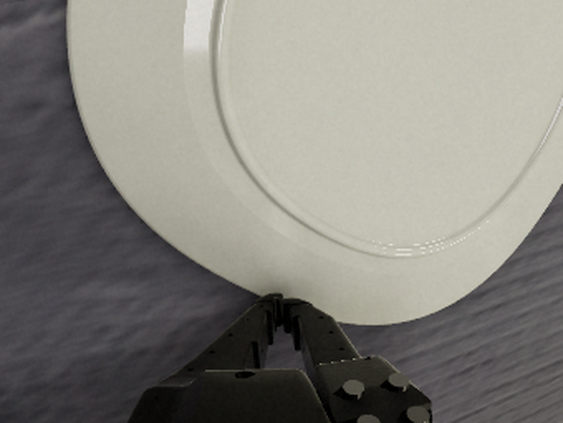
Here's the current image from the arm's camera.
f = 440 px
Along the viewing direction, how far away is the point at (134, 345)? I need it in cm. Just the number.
16.6
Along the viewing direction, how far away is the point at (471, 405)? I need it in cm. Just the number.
22.7
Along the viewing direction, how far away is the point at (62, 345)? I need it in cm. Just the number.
16.0
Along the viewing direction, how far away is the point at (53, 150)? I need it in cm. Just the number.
14.0
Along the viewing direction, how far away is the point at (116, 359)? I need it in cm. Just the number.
16.6
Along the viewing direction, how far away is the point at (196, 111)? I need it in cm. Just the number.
13.0
